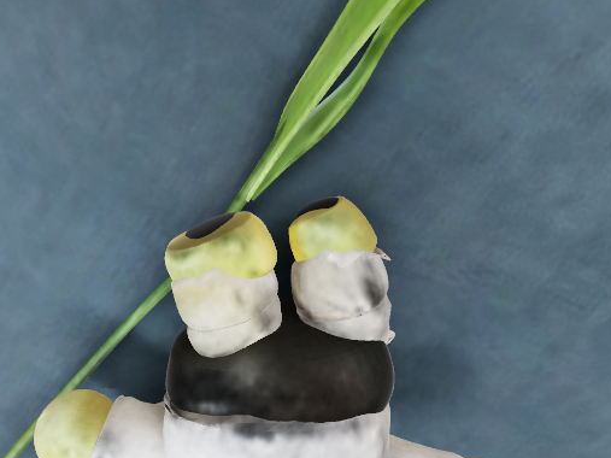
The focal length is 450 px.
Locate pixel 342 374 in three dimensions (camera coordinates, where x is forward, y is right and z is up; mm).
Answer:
(144, 11, -46)

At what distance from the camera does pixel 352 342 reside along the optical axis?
0.495 feet

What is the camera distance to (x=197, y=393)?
0.478ft

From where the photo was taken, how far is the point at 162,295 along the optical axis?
0.600 feet

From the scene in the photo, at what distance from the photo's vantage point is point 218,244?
139 mm

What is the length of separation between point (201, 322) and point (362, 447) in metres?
0.064

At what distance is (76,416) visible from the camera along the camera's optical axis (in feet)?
0.486

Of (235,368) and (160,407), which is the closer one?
(235,368)

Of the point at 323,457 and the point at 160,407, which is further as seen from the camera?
the point at 160,407

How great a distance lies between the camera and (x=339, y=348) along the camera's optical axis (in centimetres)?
14.7

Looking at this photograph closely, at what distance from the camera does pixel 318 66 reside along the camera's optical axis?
155 mm

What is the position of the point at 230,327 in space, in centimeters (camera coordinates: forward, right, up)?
(14.3, -2.5, -3.2)

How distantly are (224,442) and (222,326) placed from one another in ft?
0.118

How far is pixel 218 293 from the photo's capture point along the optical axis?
13.9cm

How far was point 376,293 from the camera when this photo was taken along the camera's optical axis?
0.492ft

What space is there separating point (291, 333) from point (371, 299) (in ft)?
0.095

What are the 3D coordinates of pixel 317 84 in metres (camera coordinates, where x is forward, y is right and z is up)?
(0.154, 0.004, 0.049)

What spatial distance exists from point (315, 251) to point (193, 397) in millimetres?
64

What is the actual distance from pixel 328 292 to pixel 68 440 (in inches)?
4.04
